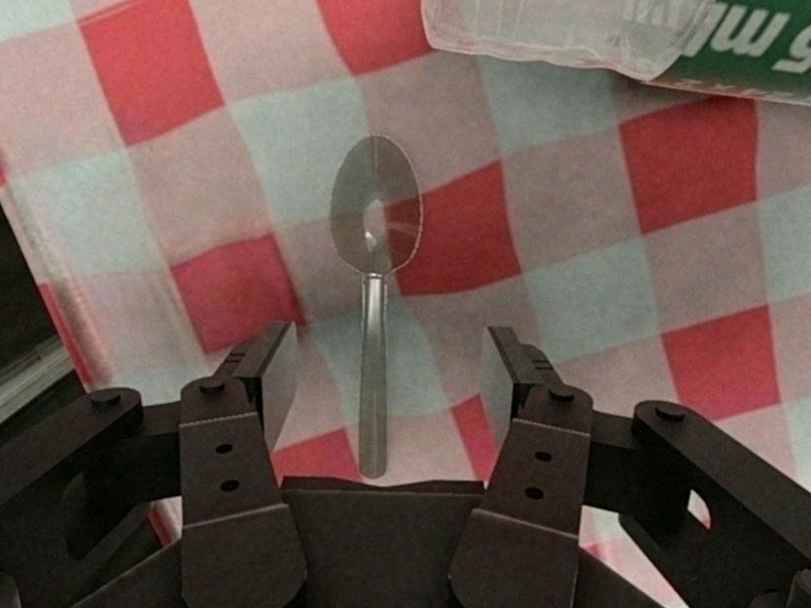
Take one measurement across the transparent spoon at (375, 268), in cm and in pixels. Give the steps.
Physical size ~ 12.5 cm
Edges: (375, 133), (375, 478)
Apparent size = 478 - 133 = 345 px
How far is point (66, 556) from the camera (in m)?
0.089
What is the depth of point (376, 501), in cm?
8.0
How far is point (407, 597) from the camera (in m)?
0.064
